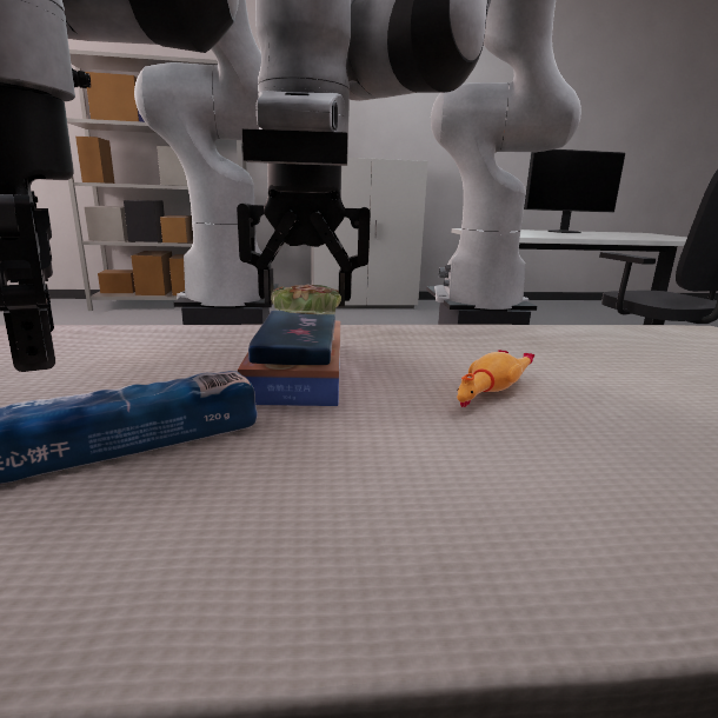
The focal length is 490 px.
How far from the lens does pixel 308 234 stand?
0.51 meters

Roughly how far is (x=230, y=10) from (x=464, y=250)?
648 millimetres

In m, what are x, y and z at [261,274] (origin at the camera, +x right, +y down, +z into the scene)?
(-0.105, -0.091, 0.531)

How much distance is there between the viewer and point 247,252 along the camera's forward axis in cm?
51.8

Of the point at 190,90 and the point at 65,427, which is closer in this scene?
the point at 65,427

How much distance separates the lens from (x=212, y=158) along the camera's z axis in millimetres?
815

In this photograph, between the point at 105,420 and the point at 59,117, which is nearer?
the point at 59,117

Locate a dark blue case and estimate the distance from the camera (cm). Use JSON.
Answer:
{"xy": [267, 346], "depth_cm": 46.9}

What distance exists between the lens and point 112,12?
0.34 metres

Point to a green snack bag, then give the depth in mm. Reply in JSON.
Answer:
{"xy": [290, 301], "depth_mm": 517}

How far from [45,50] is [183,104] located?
21.96 inches

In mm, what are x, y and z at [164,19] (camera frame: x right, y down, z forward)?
(-132, -230, 336)

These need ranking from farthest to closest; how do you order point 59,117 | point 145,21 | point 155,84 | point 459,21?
1. point 155,84
2. point 459,21
3. point 145,21
4. point 59,117

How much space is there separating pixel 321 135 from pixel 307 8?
10.9 cm

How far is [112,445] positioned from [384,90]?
422 mm

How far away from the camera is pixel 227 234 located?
850mm

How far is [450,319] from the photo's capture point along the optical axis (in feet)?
3.18

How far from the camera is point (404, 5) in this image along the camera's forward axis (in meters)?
0.43

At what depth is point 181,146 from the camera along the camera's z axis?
0.81m

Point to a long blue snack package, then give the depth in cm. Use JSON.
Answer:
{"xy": [135, 427], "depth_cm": 36.8}

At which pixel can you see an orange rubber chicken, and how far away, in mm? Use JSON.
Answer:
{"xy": [483, 371], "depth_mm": 491}
